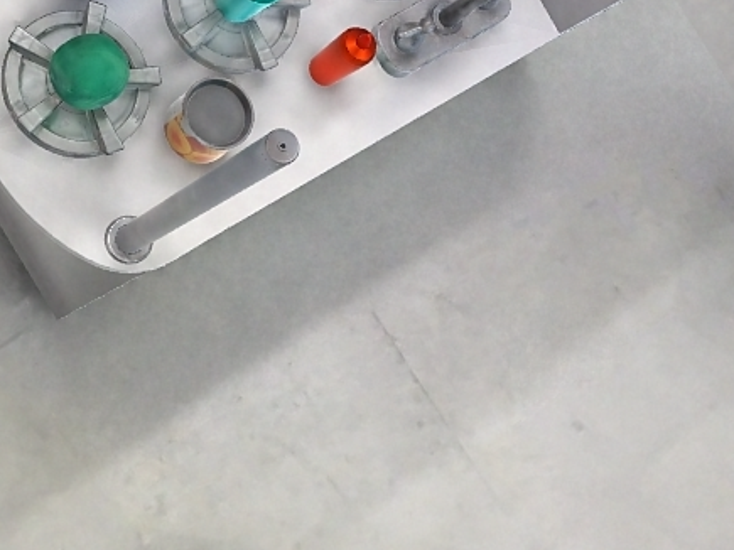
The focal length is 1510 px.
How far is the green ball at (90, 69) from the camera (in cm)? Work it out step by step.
Physical size ≈ 6.4 cm
Endpoints: (57, 92), (121, 50)
Apparent size = √((121 - 57)² + (92 - 50)²) = 77 px
Distance = focal length · physical size / apparent size = 1510 · 6.4 / 77 = 125.5 cm
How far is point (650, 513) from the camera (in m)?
1.993
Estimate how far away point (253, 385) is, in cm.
181.4
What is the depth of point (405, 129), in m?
1.963
